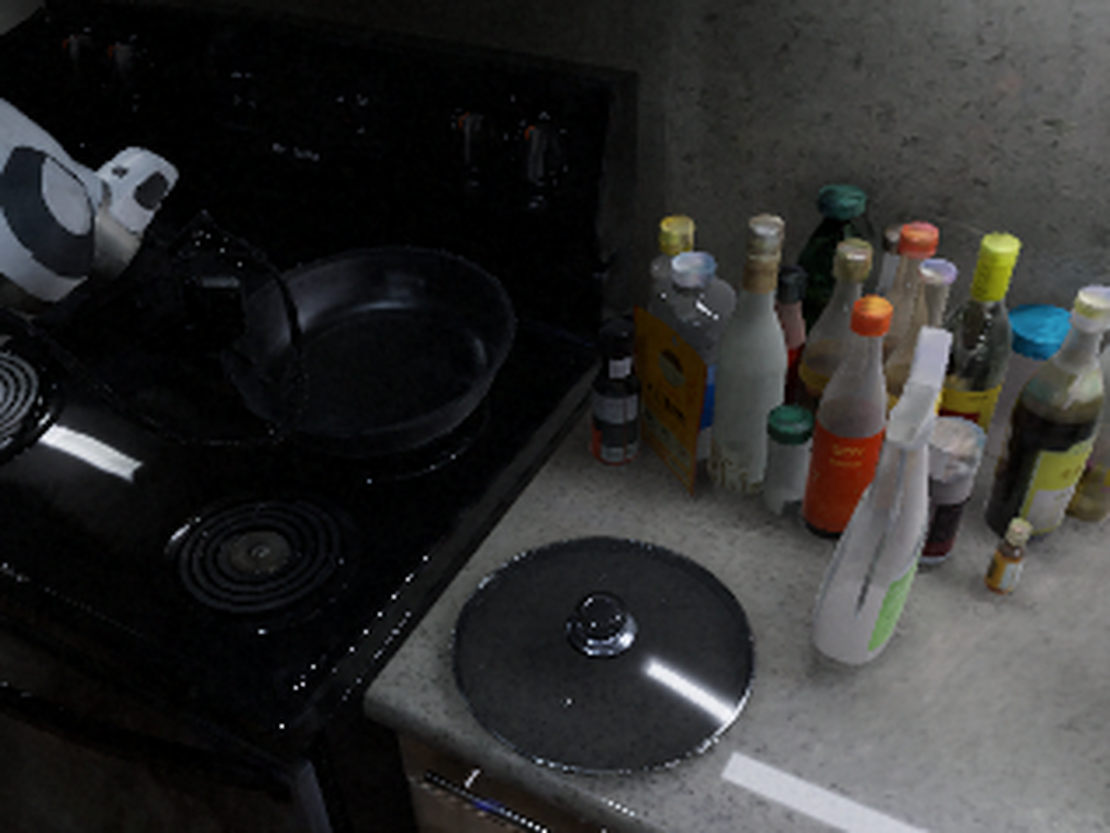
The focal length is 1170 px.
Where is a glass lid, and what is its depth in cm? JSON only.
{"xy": [590, 610], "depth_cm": 99.0}
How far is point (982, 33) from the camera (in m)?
0.991
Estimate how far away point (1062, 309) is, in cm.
108.8
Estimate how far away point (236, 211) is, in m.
1.435
